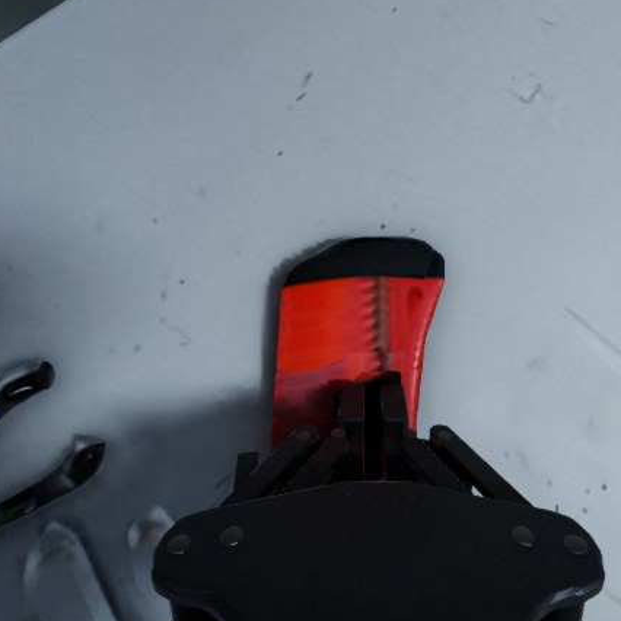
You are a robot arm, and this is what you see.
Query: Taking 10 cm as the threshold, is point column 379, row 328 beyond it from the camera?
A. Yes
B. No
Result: A.
